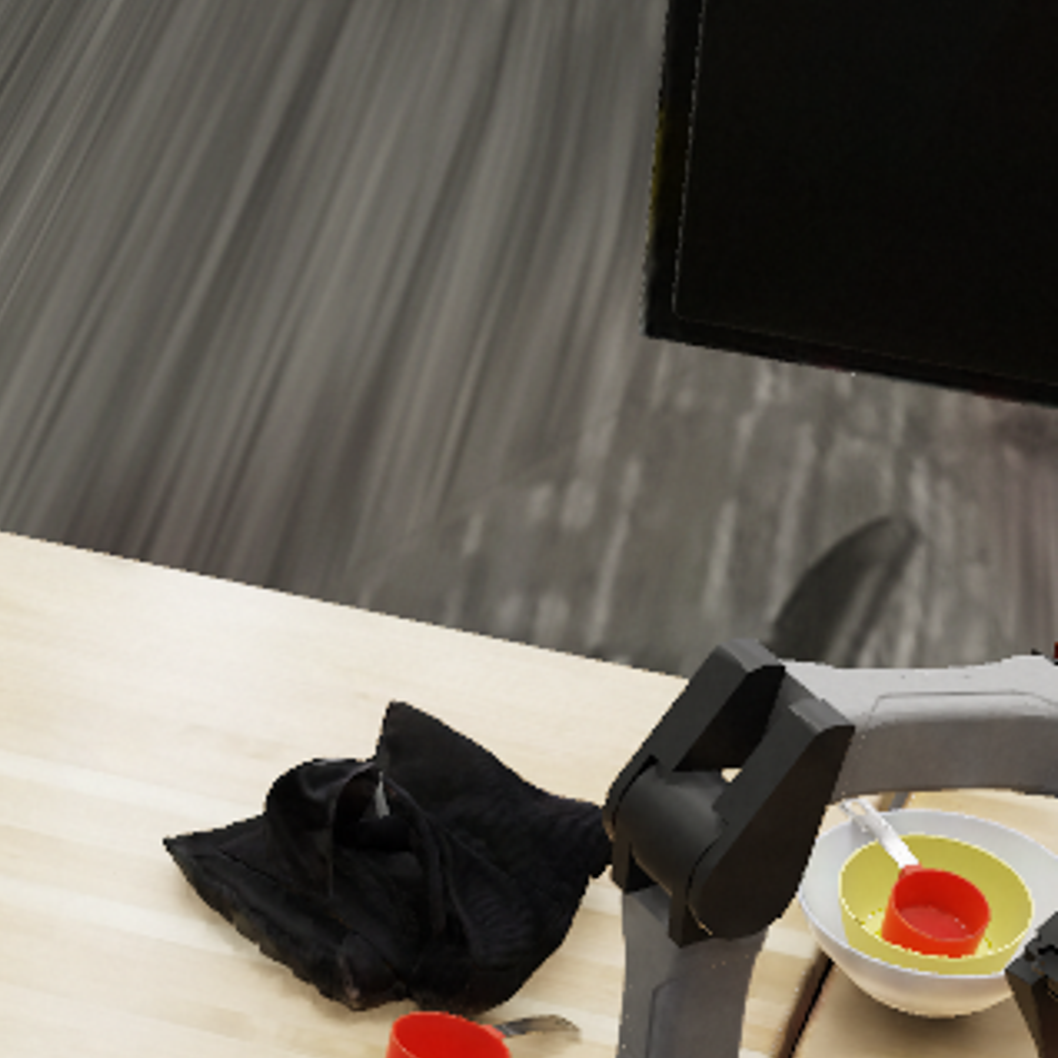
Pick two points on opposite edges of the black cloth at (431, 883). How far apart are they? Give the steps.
Actual size ~ 20.3 cm
Endpoints: (269, 786), (550, 954)
Size in pixels = sqrt((550 - 269)**2 + (954 - 786)**2) = 327 px
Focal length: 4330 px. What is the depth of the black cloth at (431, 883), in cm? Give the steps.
Distance from the camera = focal length * actual size / size in pixels = 4330 * 20.3 / 327 = 268.8 cm
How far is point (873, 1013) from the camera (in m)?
2.663
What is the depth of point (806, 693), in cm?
215.1
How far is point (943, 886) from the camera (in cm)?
267.2
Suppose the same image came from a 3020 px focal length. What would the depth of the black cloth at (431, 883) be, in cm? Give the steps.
Distance from the camera = focal length * actual size / size in pixels = 3020 * 20.3 / 327 = 187.5 cm
